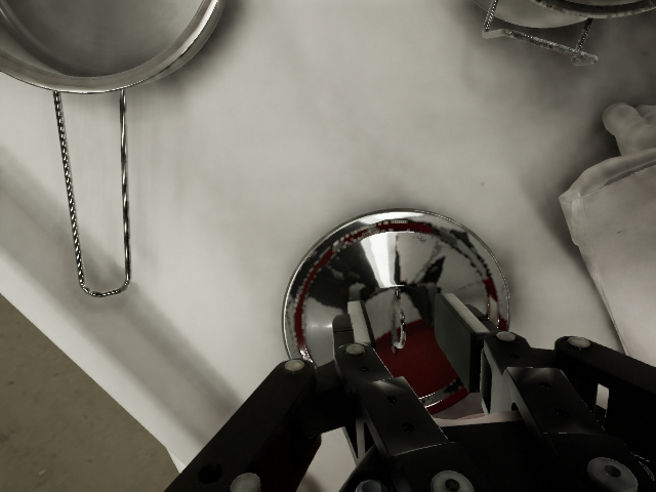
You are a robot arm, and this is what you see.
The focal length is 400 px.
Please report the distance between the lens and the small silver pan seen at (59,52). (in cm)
About 14.5 cm
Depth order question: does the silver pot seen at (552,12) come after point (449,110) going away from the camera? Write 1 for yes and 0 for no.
0
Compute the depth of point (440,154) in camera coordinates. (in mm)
About 161 mm
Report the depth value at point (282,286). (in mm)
About 172 mm
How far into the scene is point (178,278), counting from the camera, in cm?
About 17.0 cm
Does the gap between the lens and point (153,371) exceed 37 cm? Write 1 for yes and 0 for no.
0
